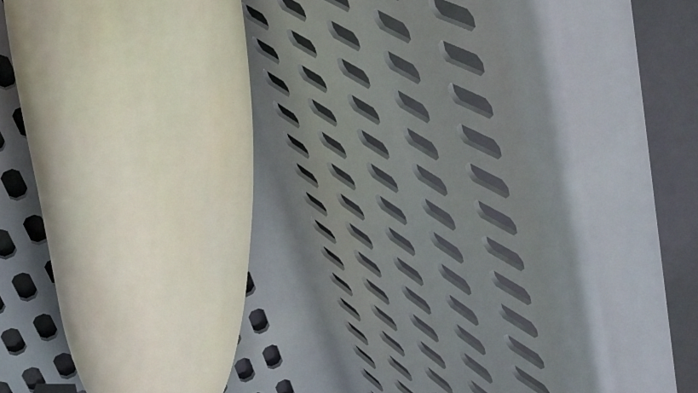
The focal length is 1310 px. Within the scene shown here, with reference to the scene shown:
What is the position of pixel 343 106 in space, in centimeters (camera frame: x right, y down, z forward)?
(-0.1, -1.6, 23.6)

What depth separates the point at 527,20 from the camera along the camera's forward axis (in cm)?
17.1

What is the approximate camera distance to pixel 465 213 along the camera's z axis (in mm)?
216

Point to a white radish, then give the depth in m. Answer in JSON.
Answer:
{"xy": [118, 68], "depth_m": 0.220}

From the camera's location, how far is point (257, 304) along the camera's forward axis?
0.305 m

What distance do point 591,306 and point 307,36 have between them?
0.072 metres

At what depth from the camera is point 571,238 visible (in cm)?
19.1

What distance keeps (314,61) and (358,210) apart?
7.7cm

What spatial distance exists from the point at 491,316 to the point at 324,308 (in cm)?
8.5

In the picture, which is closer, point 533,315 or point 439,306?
point 533,315

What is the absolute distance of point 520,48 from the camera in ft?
0.581

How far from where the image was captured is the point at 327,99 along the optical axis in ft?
0.788

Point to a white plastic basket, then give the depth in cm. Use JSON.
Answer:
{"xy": [584, 310], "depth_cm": 19.9}

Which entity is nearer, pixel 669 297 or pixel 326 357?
pixel 326 357

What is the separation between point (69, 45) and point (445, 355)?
3.68 inches

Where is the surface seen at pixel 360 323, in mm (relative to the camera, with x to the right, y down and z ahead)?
(3, 28, 291)

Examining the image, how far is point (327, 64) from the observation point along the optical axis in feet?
0.762

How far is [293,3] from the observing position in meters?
0.276
